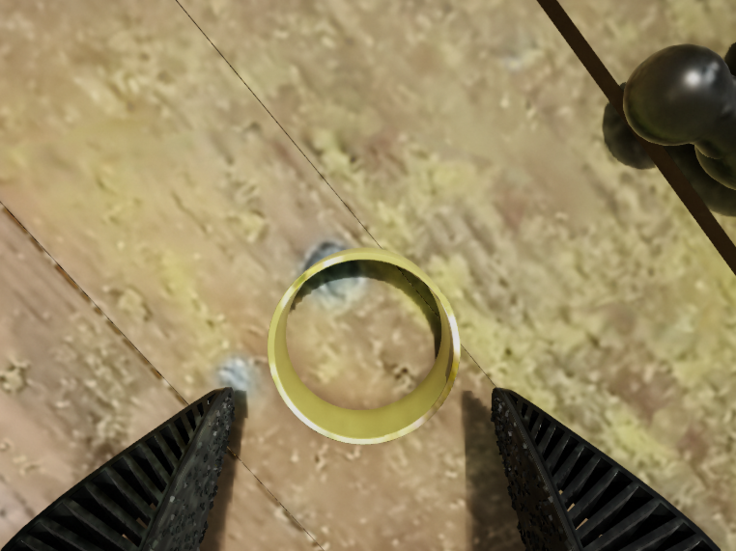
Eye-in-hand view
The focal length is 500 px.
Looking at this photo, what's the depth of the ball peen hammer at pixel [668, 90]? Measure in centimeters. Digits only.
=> 12.2
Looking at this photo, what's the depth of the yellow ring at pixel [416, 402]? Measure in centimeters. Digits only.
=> 14.3
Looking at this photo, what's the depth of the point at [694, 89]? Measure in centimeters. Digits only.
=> 11.9
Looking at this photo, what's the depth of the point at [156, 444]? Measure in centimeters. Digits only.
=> 11.0
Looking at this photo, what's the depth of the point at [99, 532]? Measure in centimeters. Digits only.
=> 9.5
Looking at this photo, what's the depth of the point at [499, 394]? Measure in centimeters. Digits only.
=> 11.9
